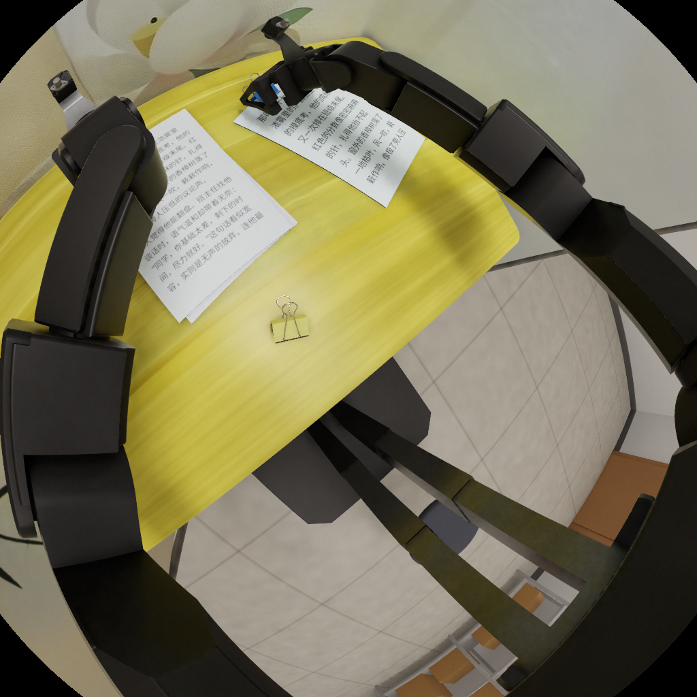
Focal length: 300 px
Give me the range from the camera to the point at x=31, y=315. 10.8 in
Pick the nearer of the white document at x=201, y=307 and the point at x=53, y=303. The point at x=53, y=303
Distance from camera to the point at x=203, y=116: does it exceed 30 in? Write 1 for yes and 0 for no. 0
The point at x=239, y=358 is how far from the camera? 15.4 in
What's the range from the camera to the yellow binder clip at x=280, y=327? 15.4 in
